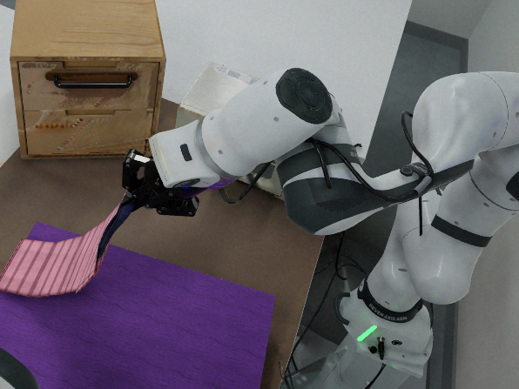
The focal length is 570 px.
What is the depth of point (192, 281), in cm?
112.8
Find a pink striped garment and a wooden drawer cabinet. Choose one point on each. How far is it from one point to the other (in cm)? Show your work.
Pink striped garment: pixel (56, 267), depth ~ 104.6 cm
Wooden drawer cabinet: pixel (89, 91), depth ~ 128.9 cm
Gap in the image plane ~ 34.1 cm
Depth gap = 128.9 - 104.6 = 24.3 cm
Straight-line distance = sqrt(gap in the image plane**2 + depth gap**2) = sqrt(34.1**2 + 24.3**2) = 41.9 cm
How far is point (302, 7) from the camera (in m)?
2.097
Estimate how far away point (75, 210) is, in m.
1.331
